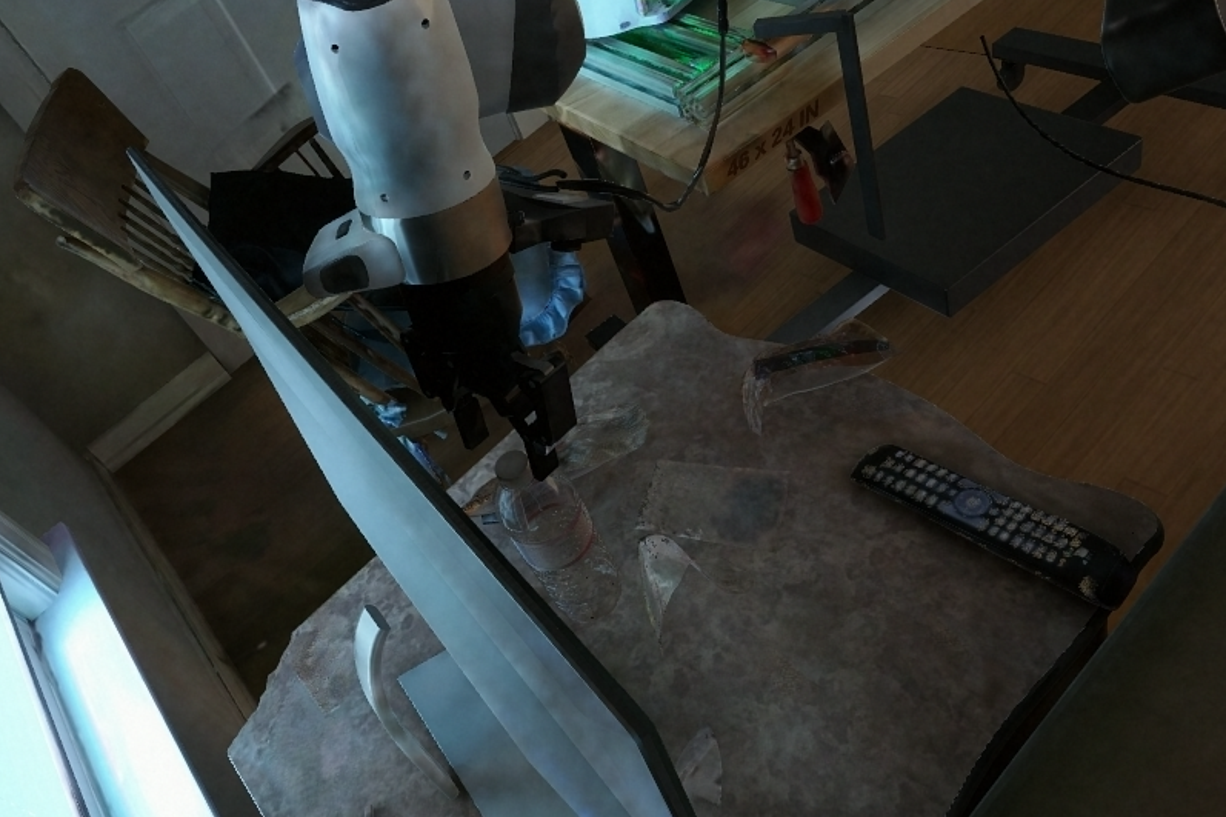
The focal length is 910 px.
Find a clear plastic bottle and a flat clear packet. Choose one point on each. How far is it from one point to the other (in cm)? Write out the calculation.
Clear plastic bottle: pixel (583, 573), depth ≈ 74.1 cm
Flat clear packet: pixel (731, 506), depth ≈ 81.4 cm
Offset across the image ≈ 14.2 cm
Depth offset = 81.4 - 74.1 = 7.3 cm
Total distance = √(offset across the image² + depth offset²) = √(14.2² + 7.3²) = 16.0 cm
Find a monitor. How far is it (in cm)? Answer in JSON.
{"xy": [514, 686], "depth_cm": 45.3}
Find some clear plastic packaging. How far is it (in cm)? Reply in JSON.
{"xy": [660, 583], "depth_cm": 71.8}
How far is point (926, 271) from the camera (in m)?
1.446
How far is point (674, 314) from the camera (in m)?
1.027
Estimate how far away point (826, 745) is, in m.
0.660
